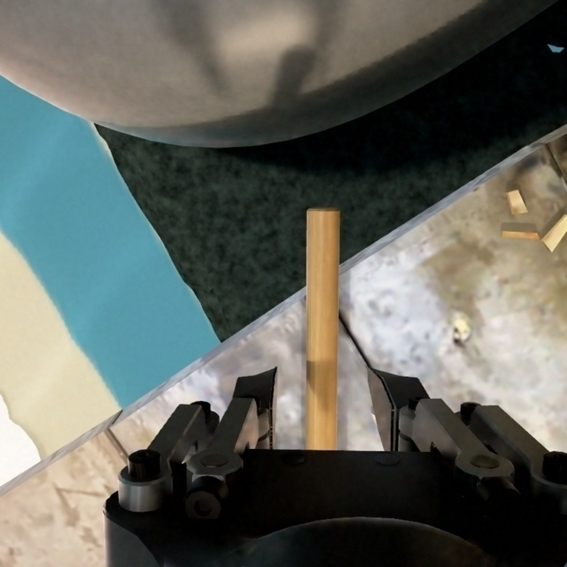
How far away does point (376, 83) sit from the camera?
0.304 metres

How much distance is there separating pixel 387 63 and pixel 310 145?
216 mm

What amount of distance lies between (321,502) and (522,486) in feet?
0.135

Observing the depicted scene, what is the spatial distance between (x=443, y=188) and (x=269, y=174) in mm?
137

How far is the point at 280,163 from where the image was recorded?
0.505m

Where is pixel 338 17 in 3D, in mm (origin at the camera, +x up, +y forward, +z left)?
(107, 260, -22)

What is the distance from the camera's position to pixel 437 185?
1.662ft

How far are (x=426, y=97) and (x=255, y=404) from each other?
0.396m

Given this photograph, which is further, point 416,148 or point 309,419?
point 416,148

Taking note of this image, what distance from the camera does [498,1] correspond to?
0.282 metres

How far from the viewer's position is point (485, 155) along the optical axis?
0.502 m

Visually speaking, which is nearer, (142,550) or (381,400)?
(142,550)

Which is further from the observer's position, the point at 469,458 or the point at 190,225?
the point at 190,225

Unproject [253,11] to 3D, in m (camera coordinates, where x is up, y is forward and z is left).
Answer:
(0.107, 0.255, 0.012)

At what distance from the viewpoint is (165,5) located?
253mm

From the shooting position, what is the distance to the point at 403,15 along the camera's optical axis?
0.875 ft

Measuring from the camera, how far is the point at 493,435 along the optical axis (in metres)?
0.143
